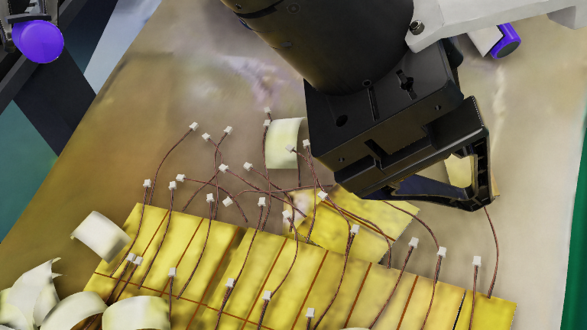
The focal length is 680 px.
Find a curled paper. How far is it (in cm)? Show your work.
Pixel: (278, 137)
Endpoints: (278, 168), (288, 118)
Apparent span = √((288 - 278)² + (168 - 118)²) = 51 px
Real span ≈ 3.1 cm
Distance = focal length · real span / apparent span = 680 · 3.1 / 51 = 41.3 cm
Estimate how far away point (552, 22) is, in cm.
41.5
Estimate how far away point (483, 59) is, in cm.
40.9
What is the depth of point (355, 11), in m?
0.252
